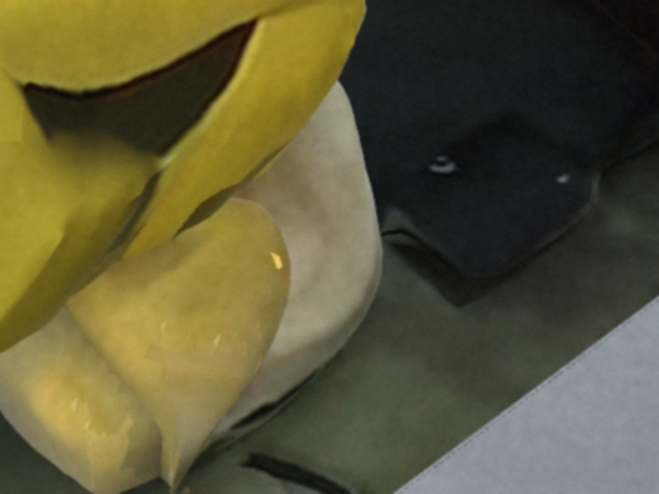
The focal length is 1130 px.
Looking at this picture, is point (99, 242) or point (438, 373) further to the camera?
point (438, 373)

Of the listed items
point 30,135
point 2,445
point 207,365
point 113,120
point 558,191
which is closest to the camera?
point 30,135

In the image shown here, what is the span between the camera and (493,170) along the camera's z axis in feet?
3.248

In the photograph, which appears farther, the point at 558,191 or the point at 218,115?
the point at 558,191

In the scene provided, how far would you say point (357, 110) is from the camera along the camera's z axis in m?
1.059

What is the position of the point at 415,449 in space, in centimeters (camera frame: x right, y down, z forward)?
(6.3, 14.9, 83.2)

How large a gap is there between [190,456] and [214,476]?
7.5 centimetres

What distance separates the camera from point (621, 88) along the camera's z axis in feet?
3.368

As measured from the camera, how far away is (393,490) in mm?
806

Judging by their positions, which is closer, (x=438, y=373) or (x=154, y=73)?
(x=154, y=73)

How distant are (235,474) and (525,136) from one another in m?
0.409

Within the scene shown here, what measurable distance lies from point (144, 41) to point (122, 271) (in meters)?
0.171

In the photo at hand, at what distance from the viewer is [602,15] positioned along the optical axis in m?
1.040

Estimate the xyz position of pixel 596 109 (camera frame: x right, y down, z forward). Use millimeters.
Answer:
(242, -125, 1026)

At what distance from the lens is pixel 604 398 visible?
0.455m

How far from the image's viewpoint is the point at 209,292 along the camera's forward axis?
0.698 meters

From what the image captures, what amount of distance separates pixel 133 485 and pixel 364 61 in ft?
1.598

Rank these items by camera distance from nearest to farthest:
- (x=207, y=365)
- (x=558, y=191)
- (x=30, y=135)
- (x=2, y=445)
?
(x=30, y=135) → (x=207, y=365) → (x=2, y=445) → (x=558, y=191)

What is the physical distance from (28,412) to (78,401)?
0.055 metres

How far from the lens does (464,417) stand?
0.852m

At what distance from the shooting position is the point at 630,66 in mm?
1028

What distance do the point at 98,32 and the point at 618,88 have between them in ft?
1.923

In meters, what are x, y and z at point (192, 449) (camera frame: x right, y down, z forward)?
(-0.090, 0.133, 0.746)
